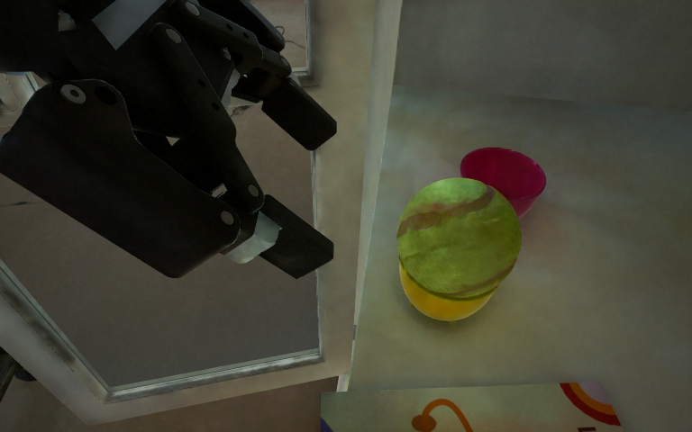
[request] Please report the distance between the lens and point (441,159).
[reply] Approximately 361 mm.
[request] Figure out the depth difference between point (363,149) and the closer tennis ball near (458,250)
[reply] Point (363,149) sits 269 mm further back.
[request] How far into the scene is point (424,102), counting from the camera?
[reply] It's about 430 mm away.
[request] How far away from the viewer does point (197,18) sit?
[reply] About 157 mm.
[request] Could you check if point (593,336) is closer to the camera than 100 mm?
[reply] no
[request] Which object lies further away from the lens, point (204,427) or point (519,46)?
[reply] Point (204,427) is the more distant one.
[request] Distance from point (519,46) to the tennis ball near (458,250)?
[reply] It's about 301 mm.
